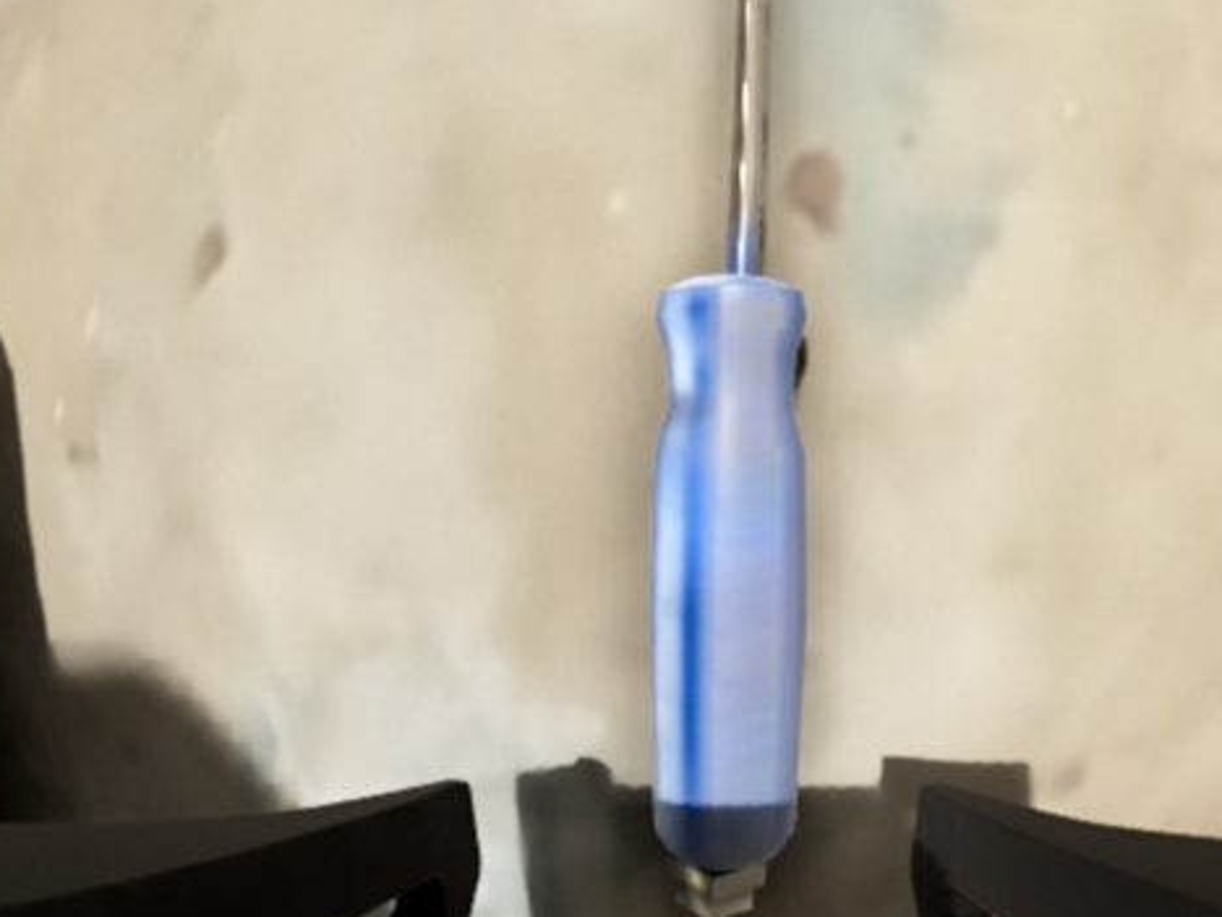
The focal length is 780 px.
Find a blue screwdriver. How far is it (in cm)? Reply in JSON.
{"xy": [748, 798], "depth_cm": 11.8}
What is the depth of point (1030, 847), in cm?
5.5
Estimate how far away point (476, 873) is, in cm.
8.6
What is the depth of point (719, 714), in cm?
11.6
